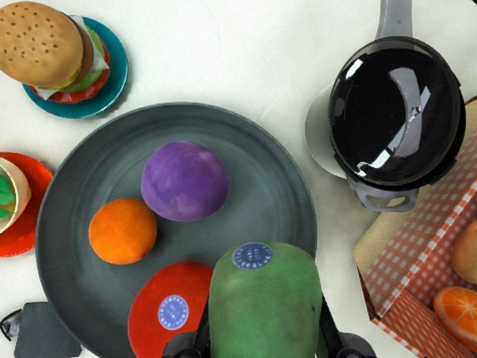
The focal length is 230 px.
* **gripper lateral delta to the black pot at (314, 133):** 4.8 centimeters to the right
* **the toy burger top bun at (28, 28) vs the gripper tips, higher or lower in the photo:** higher
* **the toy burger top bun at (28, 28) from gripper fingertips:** 24.8 centimeters
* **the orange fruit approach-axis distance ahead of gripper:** 6.3 centimeters
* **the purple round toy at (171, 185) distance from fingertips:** 9.2 centimeters
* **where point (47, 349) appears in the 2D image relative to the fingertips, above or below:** below
